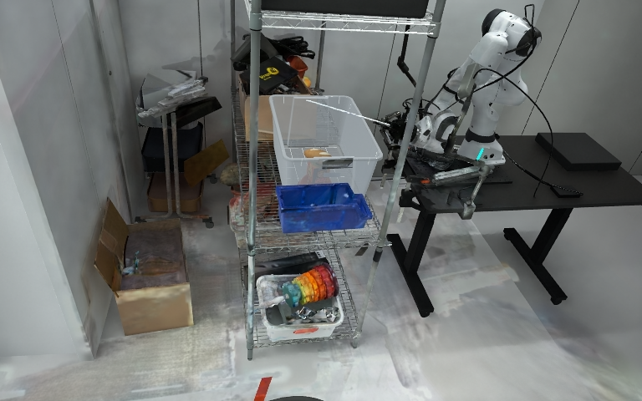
**Question:** the camera and the point at (344, 92) less than 5m apart? (yes/no)
**Answer:** yes

**Question:** the camera and the blue plastic bin @ (297, 214) less than 1.1m apart? (yes/no)
**Answer:** no

**Question:** the camera and the point at (337, 56) less than 1m apart? (yes/no)
**Answer:** no

